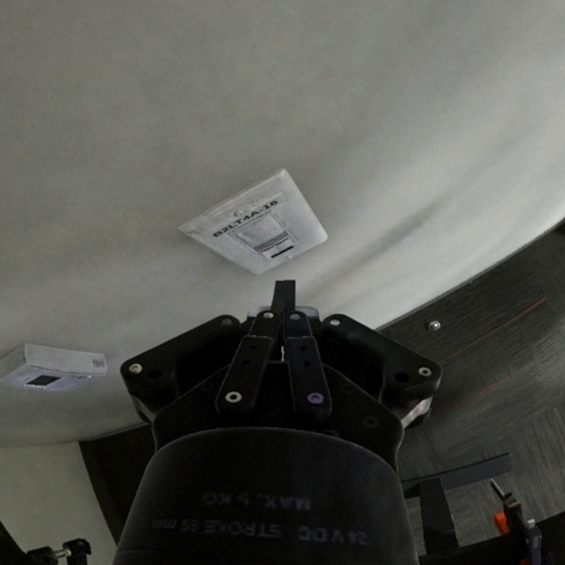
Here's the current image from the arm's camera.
Q: How far ahead of your fingertips is the white square plate near (259, 208), counting only the way the gripper faces?
A: 2.8 centimeters
Q: How far ahead of your fingertips is the spot at (417, 127), counting only the way the gripper faces?
A: 4.5 centimeters
Q: aim check on the white square plate near (259, 208), tolerance 2 centimeters
Answer yes or no.
A: no
Q: Left or right of the gripper: the spot at (548, 76)?
A: right
Q: How far apart are the jaw tips and the thermostat?
A: 27.4 centimeters
Q: How far left or right should I steer the arm to line up with the spot at (340, 289)?
A: 6.6 centimeters to the right
Q: what sideways move puts the gripper in line with the spot at (417, 127)?
A: 8.7 centimeters to the right
